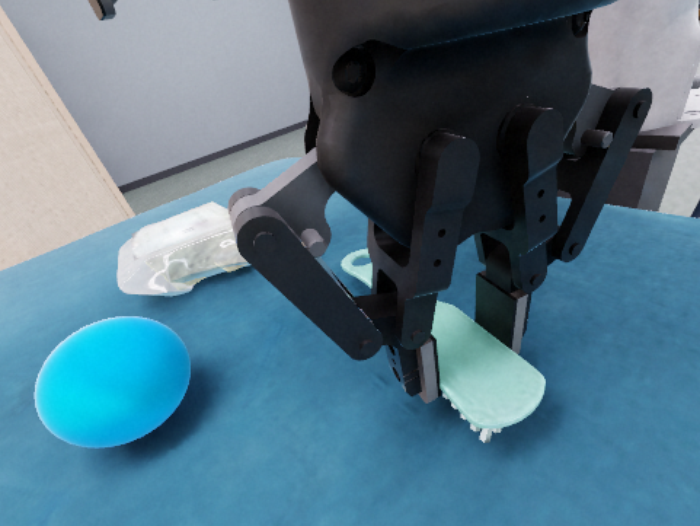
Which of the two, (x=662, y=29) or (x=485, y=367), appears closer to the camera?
(x=485, y=367)

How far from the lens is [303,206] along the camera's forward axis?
0.084 meters

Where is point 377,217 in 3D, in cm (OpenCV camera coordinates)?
(0.8, -1.2, 8.8)

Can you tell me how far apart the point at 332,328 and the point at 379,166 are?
1.81 inches

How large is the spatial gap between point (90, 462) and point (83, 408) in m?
0.055

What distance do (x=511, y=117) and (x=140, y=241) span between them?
0.324 m

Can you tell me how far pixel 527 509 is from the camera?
115mm

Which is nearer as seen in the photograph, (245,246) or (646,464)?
(245,246)

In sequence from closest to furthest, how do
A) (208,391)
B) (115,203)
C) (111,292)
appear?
(208,391) → (111,292) → (115,203)

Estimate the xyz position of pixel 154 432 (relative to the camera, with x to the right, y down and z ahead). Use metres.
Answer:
(-0.104, 0.092, 0.182)

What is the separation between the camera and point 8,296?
0.375 metres

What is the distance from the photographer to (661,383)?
0.140 m

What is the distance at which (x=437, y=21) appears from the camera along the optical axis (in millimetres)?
53

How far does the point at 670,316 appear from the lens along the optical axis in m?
0.167

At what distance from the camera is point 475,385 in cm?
12.5

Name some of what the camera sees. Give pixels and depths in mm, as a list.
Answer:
- mint green brush (475, 367): 133 mm
- blue ball (136, 375): 155 mm
- clear plastic food package (156, 265): 276 mm

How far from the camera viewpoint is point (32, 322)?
1.031 ft

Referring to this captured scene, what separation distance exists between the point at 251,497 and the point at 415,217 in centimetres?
13.9
